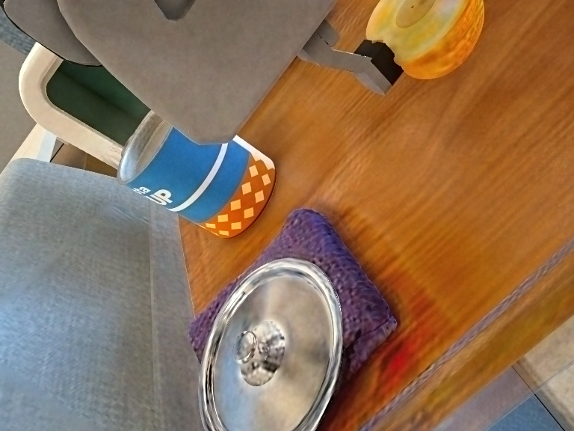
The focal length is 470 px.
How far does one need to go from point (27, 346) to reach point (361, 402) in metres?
0.255

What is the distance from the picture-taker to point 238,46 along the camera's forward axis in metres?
0.162

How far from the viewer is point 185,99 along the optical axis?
0.163 metres

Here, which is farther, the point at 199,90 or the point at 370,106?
the point at 370,106

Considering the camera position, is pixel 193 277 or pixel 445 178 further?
pixel 193 277

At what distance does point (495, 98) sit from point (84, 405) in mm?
315

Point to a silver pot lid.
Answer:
(261, 361)

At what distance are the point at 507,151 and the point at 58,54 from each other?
17.5 centimetres

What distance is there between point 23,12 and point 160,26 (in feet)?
0.136

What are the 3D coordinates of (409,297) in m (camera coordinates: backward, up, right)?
(-0.197, -0.035, 0.052)

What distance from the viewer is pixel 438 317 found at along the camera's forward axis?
18.2 cm

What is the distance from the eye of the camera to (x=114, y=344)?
376mm

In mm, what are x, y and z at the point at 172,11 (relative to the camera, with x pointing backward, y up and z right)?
(-153, 66, -37)

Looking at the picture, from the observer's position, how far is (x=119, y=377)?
0.354 metres

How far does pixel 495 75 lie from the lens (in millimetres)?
219

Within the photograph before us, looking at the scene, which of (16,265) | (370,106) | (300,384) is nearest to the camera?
(300,384)

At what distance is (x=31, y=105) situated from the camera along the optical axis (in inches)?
14.21

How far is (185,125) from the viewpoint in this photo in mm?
167
